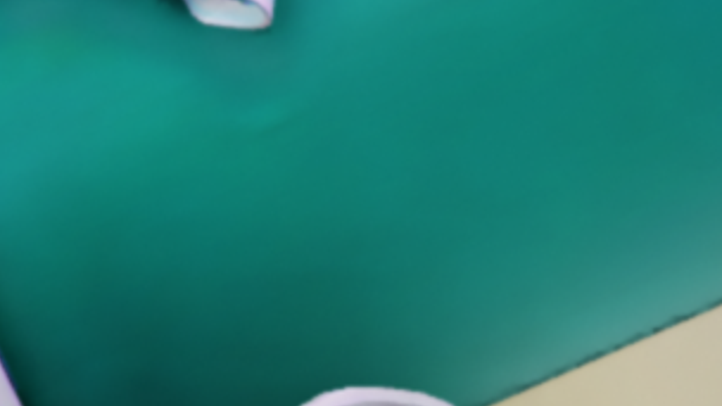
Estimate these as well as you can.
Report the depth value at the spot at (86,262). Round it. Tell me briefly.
Close to 10 inches.

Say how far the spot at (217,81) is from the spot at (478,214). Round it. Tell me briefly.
~3 inches

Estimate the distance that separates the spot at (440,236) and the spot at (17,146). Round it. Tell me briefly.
4 inches or so.

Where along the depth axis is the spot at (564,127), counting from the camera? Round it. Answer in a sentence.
I'd say 10 inches.

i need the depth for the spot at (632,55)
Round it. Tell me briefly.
Approximately 10 inches.

